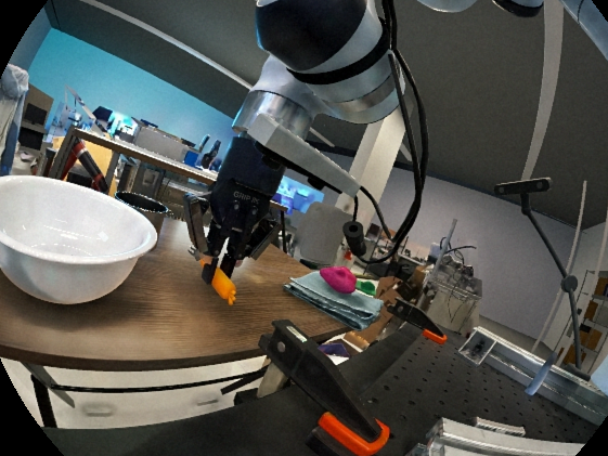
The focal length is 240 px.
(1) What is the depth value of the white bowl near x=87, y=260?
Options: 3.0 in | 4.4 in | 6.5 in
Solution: 4.4 in
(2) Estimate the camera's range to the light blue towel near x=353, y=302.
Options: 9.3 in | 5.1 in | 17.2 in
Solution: 17.2 in
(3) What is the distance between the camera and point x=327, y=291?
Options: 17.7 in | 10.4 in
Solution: 17.7 in
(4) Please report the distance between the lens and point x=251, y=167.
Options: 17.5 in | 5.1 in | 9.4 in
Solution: 9.4 in
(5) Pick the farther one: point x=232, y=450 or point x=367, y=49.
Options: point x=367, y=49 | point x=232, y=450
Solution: point x=367, y=49
